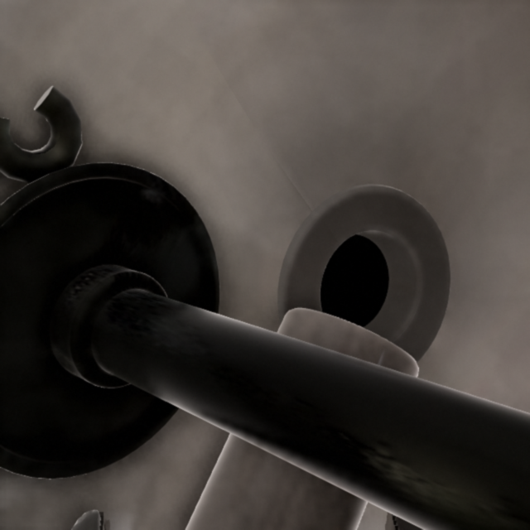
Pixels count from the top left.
side offset from the fingertips to pixel [185, 138]: 1.2 centimetres left.
hand lateral shift for pixel [352, 284]: 2.8 centimetres right.
pixel [65, 187] left or right of hand: Left.
EE-frame vertical error pixel [352, 284]: 0.4 centimetres up.
pixel [185, 138] depth along approach from the fingertips: 4.1 centimetres.
depth at pixel [65, 187]: 8.3 centimetres.
